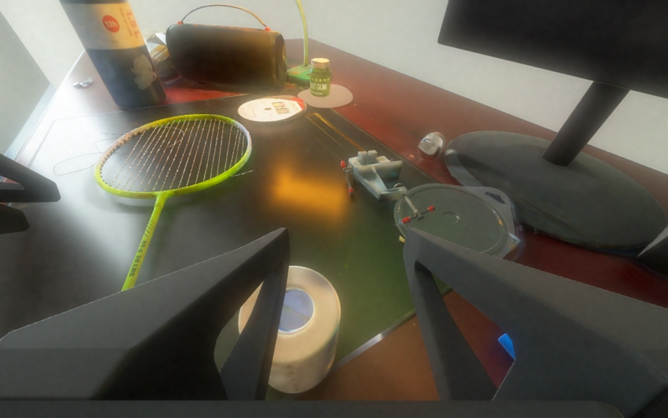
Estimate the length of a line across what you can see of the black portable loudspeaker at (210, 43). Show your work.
Real size ~ 26.3 cm
Edge pixels: (165, 39), (285, 52)
Size in the image = sqrt((285 - 165)**2 + (52 - 39)**2) = 121 px
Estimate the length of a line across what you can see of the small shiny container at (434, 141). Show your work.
Real size ~ 4.7 cm
Edge pixels: (422, 157), (441, 133)
Size in the image = sqrt((441 - 422)**2 + (157 - 133)**2) = 31 px
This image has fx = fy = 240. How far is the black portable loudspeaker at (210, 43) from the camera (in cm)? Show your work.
Distance from the camera = focal length * real size / size in the image = 240 * 26.3 / 121 = 52.2 cm
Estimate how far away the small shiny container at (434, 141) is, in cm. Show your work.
Distance from the camera = focal length * real size / size in the image = 240 * 4.7 / 31 = 36.4 cm
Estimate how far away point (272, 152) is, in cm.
39.0
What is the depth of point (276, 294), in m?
0.086
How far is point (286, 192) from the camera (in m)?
0.317
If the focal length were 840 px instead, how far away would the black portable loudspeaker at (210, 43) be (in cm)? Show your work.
Distance from the camera = focal length * real size / size in the image = 840 * 26.3 / 121 = 182.6 cm
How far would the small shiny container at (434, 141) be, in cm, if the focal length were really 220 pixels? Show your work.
Distance from the camera = focal length * real size / size in the image = 220 * 4.7 / 31 = 33.4 cm
